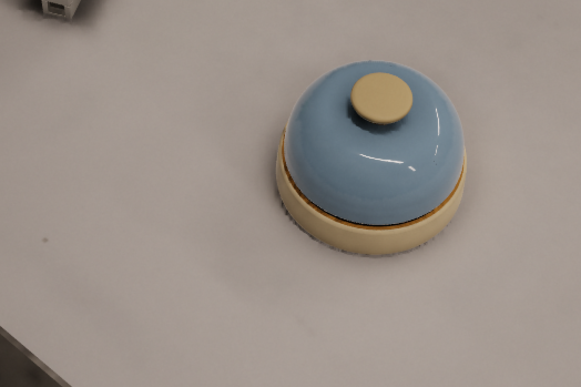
**Question:** Width of the blue bell near [349, 125] please. Reply in plain English.
**Answer:** Width-wise, the blue bell near [349, 125] comes in at 60 mm.

**Question:** Please report the distance between the lens and the blue bell near [349, 125]. Reply in plain English.
**Answer:** From the look of it, the blue bell near [349, 125] is 351 mm from the camera.

